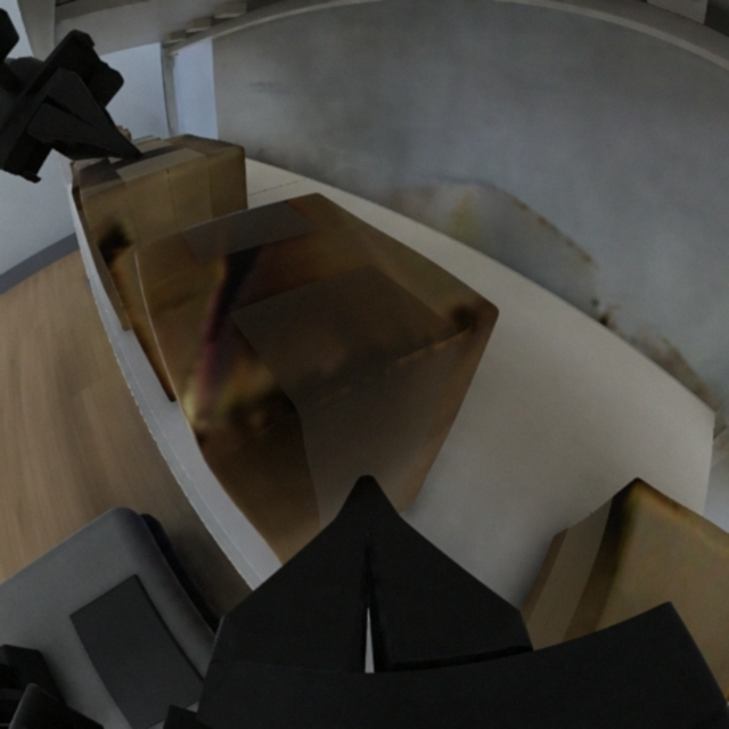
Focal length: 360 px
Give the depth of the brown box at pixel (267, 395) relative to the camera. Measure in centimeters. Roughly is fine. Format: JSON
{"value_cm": 7}
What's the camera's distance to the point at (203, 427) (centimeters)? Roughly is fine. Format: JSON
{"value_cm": 6}
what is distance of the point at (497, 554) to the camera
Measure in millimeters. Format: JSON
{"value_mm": 179}
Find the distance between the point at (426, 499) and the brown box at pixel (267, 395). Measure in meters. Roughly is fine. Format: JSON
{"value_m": 0.16}
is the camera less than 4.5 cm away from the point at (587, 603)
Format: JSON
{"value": false}
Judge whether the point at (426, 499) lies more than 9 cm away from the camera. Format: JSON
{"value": true}
